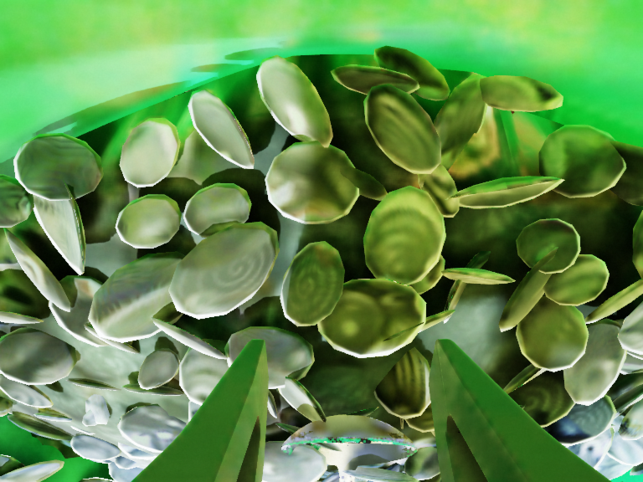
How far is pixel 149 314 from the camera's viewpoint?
0.385 ft

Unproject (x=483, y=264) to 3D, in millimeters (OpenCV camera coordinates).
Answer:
(42, 6, 124)

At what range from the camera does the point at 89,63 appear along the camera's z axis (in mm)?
67

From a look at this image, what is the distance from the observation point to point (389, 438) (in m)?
0.11

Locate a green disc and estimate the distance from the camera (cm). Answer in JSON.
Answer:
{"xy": [362, 304], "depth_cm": 11.3}

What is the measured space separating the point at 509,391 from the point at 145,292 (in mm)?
102

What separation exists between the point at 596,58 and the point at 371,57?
51 mm

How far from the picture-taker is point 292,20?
63 millimetres

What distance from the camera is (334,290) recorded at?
11.0 cm

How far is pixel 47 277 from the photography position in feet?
0.39

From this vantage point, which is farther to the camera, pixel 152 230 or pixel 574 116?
pixel 574 116

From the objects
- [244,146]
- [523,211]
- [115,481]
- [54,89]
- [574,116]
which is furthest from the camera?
[115,481]

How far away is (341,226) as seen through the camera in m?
0.12

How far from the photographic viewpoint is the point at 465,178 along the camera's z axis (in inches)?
4.49

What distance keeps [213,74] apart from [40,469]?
16.3 cm

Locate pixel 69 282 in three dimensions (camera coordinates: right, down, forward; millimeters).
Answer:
(-66, 11, 124)

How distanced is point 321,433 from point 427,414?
47mm

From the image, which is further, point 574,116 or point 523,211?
point 574,116
